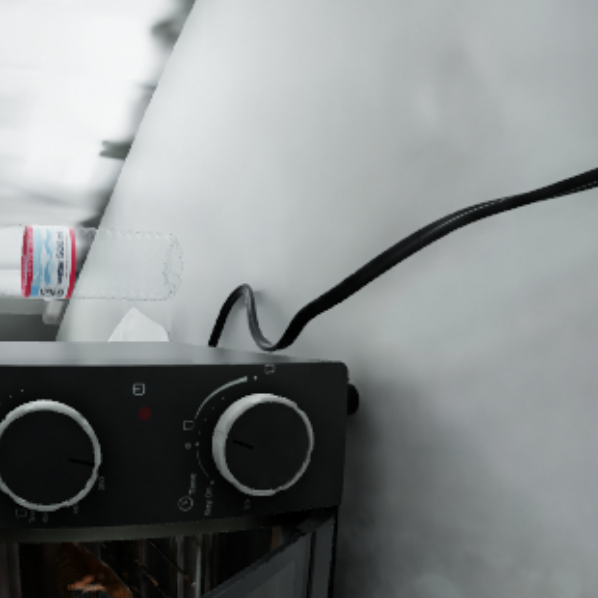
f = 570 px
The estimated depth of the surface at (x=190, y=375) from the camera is 23 cm.
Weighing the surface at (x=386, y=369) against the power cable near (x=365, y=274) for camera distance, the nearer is the power cable near (x=365, y=274).
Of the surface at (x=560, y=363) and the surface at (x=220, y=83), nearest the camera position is the surface at (x=560, y=363).
